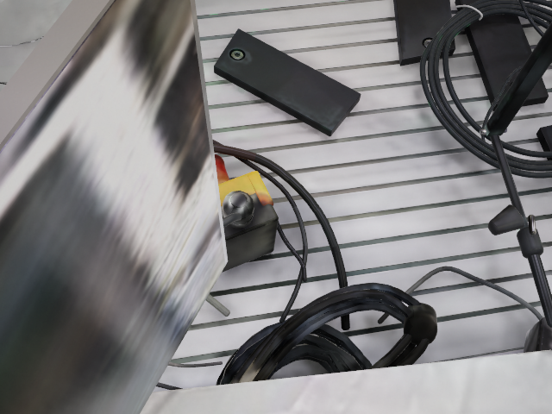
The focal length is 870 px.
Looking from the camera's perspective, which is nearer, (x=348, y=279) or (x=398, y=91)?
(x=348, y=279)

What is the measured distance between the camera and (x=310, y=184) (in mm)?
892

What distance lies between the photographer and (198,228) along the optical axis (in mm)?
532

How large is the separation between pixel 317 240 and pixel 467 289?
15.4 cm

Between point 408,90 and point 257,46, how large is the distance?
173 millimetres

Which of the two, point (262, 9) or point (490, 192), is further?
point (262, 9)

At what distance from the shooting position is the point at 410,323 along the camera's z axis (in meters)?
0.771

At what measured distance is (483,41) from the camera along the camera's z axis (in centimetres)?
96.8

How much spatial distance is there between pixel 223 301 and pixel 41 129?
1.768 ft

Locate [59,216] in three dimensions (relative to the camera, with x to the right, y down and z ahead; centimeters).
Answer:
(-8.6, 0.4, 34.7)

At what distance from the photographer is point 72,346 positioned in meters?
0.418

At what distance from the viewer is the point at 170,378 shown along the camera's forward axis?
793 mm

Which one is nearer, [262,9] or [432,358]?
[432,358]

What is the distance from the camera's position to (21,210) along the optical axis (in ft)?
1.035

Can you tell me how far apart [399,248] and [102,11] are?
0.597m

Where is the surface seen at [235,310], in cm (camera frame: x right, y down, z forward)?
(-3.8, 9.9, 82.6)

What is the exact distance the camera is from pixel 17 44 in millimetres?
676

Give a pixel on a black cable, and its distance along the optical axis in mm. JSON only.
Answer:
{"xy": [297, 210], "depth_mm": 825}
